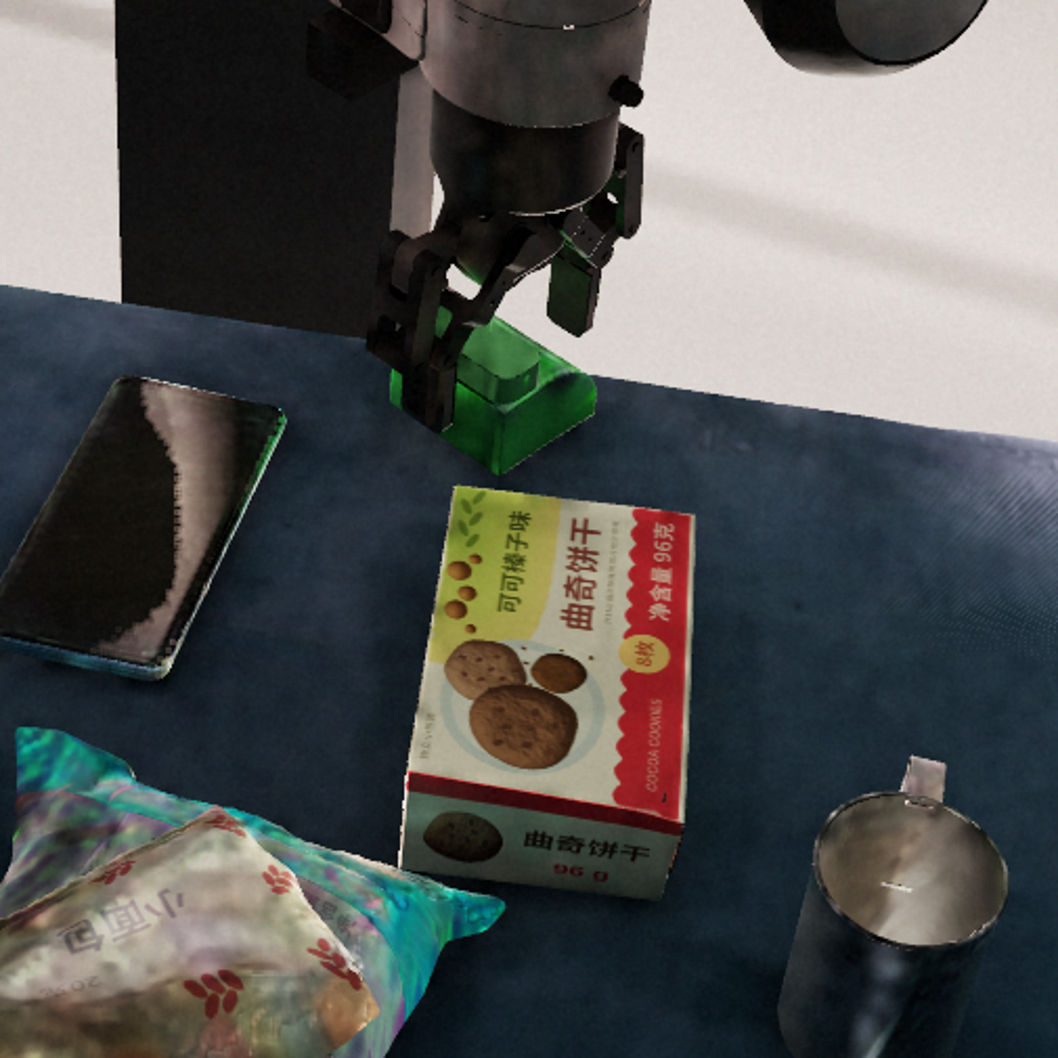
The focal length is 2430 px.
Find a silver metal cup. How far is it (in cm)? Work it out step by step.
Pixel: (924, 937)
Opposite edges: (800, 909), (977, 974)
Apparent size = √((977 − 800)² + (974 − 909)²) = 189 px
True size ≈ 6.2 cm
Distance from the camera = focal length × true size / apparent size = 2430 × 6.2 / 189 = 79.7 cm
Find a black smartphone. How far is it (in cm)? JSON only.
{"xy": [153, 459], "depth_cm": 100.1}
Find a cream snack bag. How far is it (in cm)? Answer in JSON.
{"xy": [204, 960], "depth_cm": 71.7}
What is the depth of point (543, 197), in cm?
95.9
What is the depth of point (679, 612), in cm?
91.5
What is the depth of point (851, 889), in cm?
84.7
